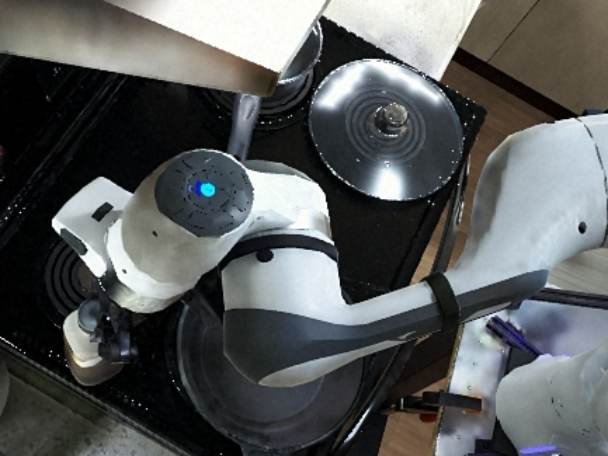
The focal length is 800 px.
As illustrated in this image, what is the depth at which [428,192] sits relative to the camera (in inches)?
50.79

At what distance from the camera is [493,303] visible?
0.62m

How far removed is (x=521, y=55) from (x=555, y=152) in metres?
1.88

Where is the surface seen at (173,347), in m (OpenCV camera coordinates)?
(-0.183, 0.167, 1.116)

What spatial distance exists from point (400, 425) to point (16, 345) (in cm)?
128.9

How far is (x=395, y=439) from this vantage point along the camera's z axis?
2.10 meters

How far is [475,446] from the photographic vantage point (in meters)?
1.27

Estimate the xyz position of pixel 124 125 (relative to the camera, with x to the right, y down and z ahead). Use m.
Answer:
(-0.281, -0.160, 1.224)

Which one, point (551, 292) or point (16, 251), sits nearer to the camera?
point (16, 251)

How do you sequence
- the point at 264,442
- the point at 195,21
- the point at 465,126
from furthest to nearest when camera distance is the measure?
the point at 465,126
the point at 264,442
the point at 195,21

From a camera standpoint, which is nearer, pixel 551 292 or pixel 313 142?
pixel 313 142

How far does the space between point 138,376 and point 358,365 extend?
0.31 m

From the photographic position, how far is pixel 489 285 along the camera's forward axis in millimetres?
617

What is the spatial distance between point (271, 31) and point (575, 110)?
226.8cm

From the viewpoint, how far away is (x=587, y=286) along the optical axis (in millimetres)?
1441

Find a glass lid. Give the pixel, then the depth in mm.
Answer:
[398, 145], 1289 mm

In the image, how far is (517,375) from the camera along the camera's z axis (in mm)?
1272

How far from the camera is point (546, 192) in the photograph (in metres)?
0.62
